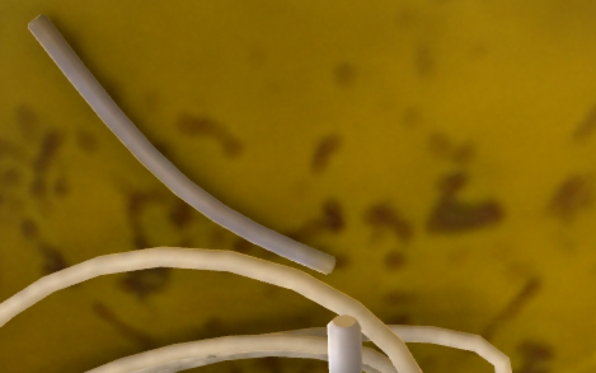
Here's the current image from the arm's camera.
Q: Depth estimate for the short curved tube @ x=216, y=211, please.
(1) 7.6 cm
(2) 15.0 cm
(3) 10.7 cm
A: (2) 15.0 cm
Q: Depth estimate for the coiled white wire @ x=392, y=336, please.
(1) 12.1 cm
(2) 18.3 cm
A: (1) 12.1 cm
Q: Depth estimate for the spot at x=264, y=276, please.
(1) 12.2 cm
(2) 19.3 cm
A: (1) 12.2 cm
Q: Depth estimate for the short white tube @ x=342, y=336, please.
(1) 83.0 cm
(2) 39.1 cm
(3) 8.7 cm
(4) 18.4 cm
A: (3) 8.7 cm
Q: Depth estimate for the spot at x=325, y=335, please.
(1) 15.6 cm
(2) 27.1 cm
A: (1) 15.6 cm
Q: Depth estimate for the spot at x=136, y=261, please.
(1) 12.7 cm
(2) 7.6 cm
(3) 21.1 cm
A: (1) 12.7 cm
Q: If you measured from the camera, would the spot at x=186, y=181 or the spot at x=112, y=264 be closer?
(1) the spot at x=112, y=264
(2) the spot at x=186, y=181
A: (1) the spot at x=112, y=264
